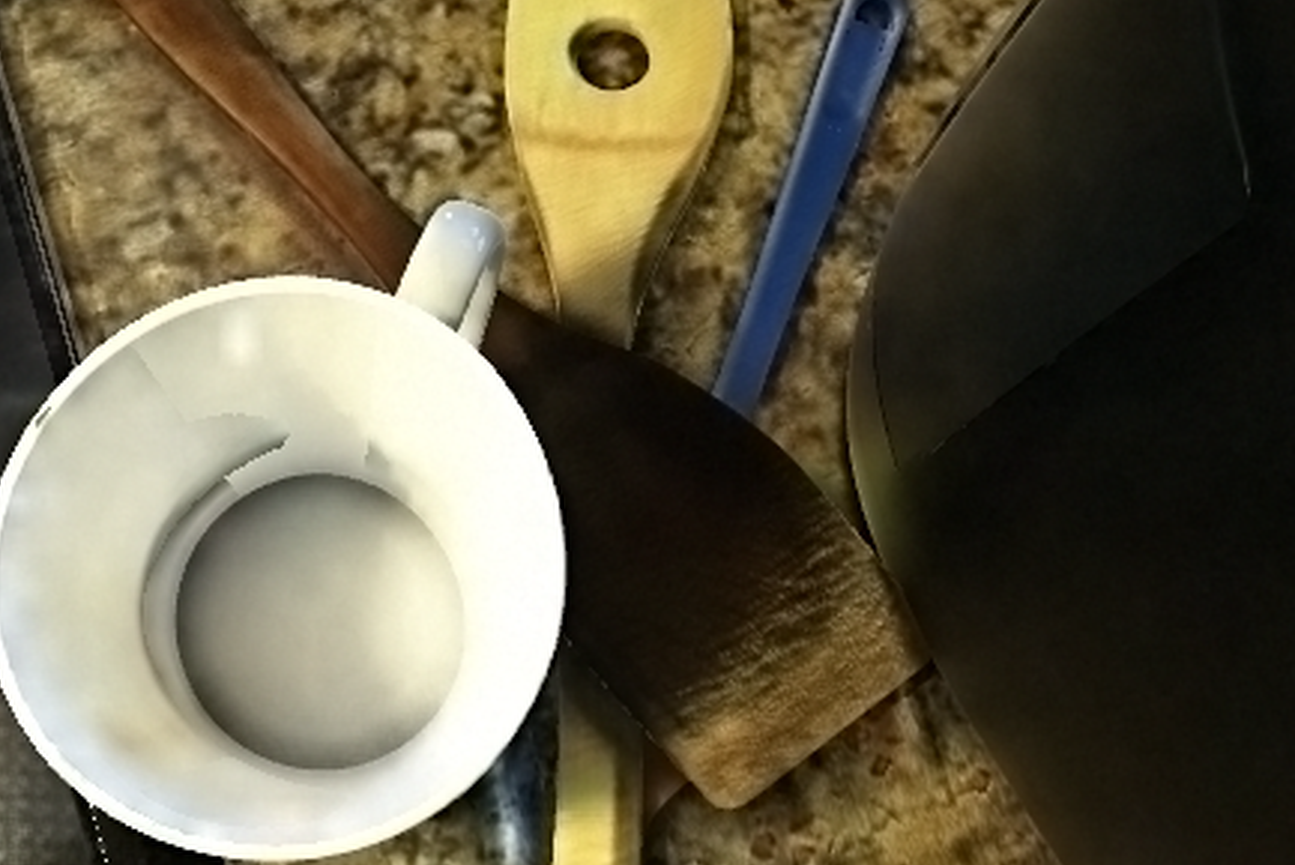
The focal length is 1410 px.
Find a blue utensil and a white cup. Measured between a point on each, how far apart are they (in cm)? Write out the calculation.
Blue utensil: pixel (788, 228), depth: about 37.3 cm
White cup: pixel (324, 543), depth: about 31.4 cm
Difference in the image plane: about 14.2 cm
Depth difference = 37.3 - 31.4 = 5.9 cm
Total distance = sqrt(difference in the image plane^2 + depth difference^2) = sqrt(14.2^2 + 5.9^2) = 15.4 cm
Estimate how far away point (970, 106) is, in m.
0.275
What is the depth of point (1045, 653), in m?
0.291
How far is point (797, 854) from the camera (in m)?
0.360
